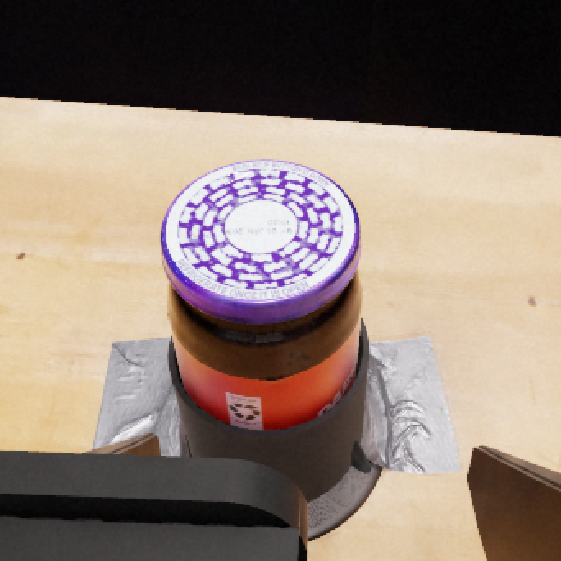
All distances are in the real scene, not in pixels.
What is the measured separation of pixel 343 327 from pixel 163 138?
0.28 meters

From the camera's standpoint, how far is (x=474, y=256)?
0.38 m

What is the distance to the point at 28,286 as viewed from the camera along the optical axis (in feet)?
1.23

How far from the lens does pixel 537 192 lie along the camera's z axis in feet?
1.35

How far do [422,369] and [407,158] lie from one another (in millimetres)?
163

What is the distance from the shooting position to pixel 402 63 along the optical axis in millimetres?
739

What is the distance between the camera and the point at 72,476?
0.136 feet

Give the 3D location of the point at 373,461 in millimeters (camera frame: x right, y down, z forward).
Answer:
(41, 78, 299)

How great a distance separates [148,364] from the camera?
0.34 m

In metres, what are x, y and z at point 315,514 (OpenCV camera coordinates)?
(0.015, 0.096, 0.288)

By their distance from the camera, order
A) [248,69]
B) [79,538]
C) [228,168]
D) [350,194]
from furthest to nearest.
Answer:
[248,69] → [350,194] → [228,168] → [79,538]

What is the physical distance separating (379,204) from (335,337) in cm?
20.4

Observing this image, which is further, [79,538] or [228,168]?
[228,168]

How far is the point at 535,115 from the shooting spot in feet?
2.42

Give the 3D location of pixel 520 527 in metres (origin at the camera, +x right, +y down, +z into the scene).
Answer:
(0.044, 0.045, 0.125)

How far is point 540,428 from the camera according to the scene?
1.028 feet

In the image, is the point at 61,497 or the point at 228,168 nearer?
the point at 61,497

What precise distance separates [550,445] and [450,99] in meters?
0.54

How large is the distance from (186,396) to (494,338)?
6.85 inches

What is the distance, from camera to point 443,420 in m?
0.32

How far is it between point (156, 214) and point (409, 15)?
17.27 inches

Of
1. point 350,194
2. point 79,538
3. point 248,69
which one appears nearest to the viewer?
point 79,538
